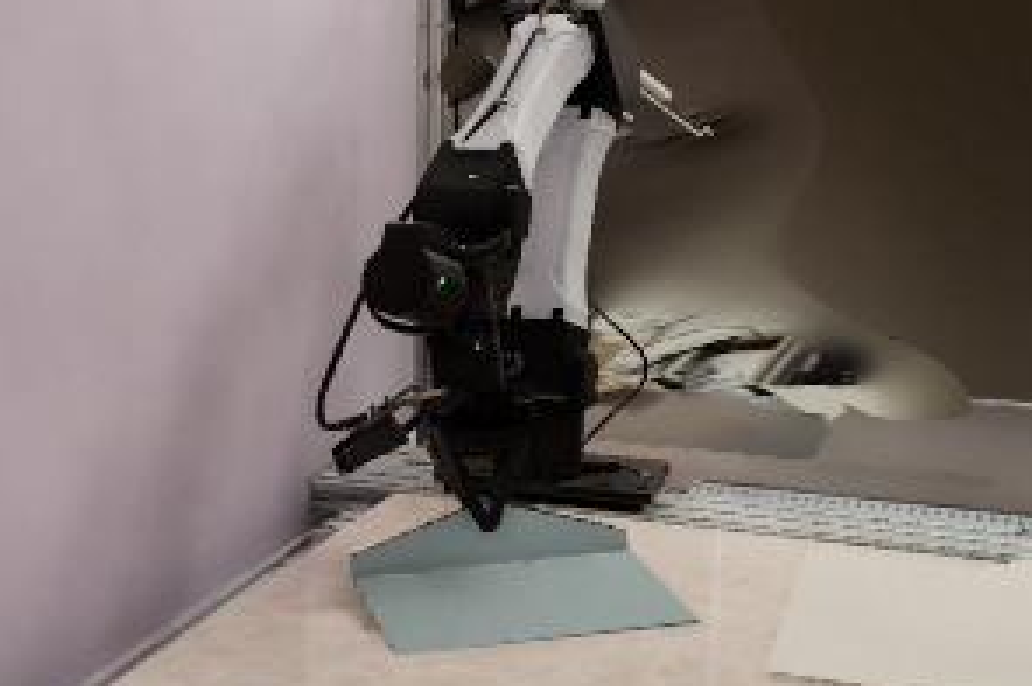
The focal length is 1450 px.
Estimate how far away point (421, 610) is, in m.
1.00
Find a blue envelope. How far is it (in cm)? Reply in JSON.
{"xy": [432, 624], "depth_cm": 98.7}
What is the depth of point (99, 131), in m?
1.01
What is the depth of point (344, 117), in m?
1.39
